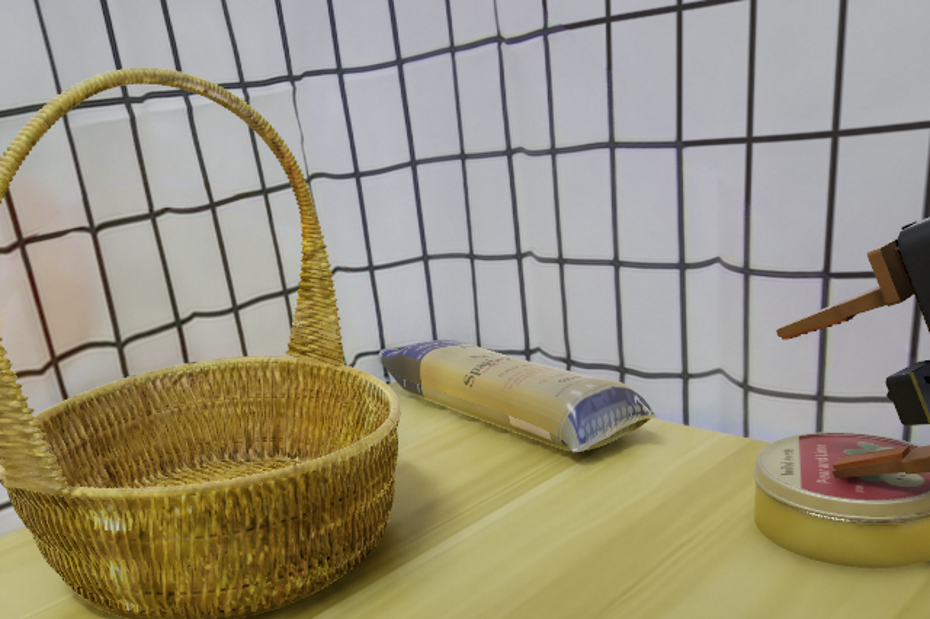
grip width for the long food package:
5.9 centimetres
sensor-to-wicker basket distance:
43.8 centimetres
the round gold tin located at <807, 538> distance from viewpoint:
45.0 centimetres
